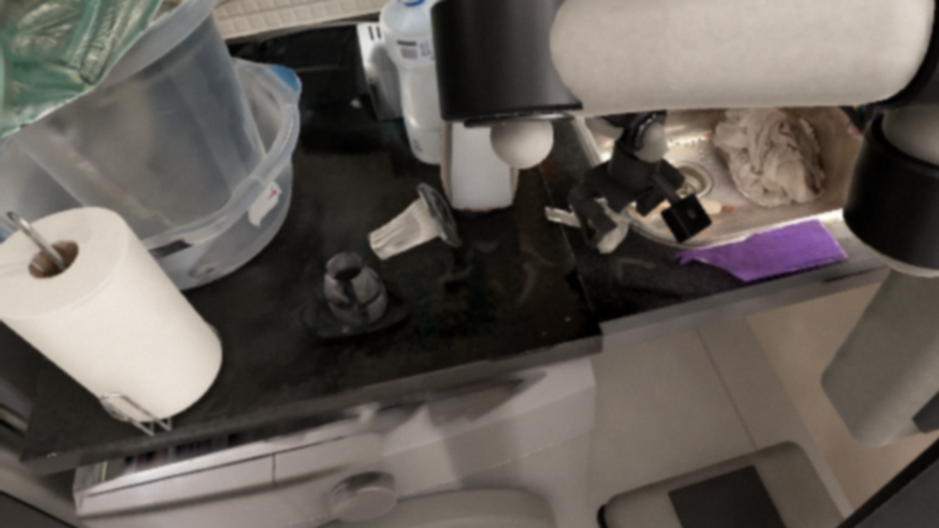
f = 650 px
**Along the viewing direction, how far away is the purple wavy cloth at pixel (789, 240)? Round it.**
around 82cm

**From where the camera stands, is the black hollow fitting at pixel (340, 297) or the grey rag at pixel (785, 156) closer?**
the black hollow fitting

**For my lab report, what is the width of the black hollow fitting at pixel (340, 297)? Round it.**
around 9cm

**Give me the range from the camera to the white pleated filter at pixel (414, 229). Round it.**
around 80cm

